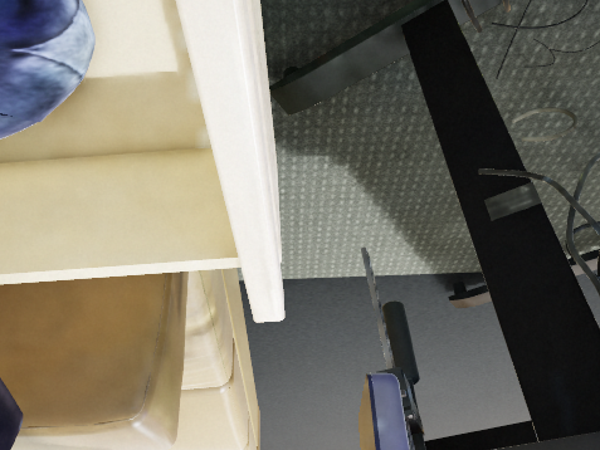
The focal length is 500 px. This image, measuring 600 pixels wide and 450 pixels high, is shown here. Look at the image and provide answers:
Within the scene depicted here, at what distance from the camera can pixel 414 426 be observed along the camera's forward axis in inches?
17.33

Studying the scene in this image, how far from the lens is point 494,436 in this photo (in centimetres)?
45.0

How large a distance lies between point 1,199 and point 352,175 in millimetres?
933

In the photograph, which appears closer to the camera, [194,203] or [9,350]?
[194,203]

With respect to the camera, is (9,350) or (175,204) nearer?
(175,204)

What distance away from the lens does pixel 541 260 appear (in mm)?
496

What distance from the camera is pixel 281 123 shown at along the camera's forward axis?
41.56 inches

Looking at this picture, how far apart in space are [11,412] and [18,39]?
0.187m

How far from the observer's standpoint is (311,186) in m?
1.220

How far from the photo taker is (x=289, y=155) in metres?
1.131

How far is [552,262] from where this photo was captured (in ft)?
1.607

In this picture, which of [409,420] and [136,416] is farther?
[409,420]

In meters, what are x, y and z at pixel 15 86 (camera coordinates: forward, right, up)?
(0.258, -0.150, 0.073)

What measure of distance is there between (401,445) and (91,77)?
282mm

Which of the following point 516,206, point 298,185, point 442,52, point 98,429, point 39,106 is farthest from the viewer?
point 298,185

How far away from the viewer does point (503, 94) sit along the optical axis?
1032mm

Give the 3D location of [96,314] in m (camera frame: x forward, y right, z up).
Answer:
(0.435, -0.181, -0.080)

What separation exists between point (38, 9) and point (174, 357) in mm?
322

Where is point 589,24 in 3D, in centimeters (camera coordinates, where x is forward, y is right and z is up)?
(91.6, 52.5, 36.4)

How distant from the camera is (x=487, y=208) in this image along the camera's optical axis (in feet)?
1.829

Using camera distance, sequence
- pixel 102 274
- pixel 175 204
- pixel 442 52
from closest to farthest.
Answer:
pixel 102 274 → pixel 175 204 → pixel 442 52

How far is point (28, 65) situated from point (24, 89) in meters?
0.016

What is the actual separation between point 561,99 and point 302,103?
0.557m
